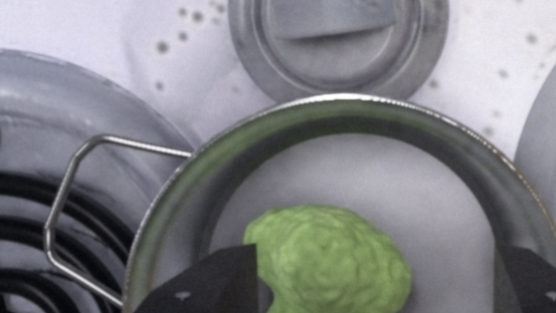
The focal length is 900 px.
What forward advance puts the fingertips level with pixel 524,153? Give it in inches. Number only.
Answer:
1.7
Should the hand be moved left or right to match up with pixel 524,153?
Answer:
right
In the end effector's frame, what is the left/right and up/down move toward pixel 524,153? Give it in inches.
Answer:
right: 1.4 and up: 0.9
